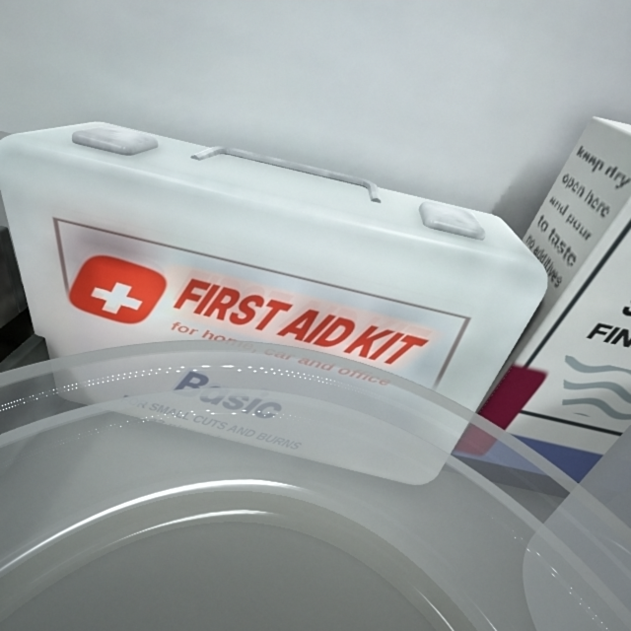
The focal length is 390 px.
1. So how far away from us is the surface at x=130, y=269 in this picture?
Approx. 15.1cm
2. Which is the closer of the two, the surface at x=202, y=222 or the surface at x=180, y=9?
The surface at x=202, y=222
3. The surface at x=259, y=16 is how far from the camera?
Approx. 16.8cm
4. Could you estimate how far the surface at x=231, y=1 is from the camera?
Approx. 16.6cm
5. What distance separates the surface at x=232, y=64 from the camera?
Approx. 18.0cm
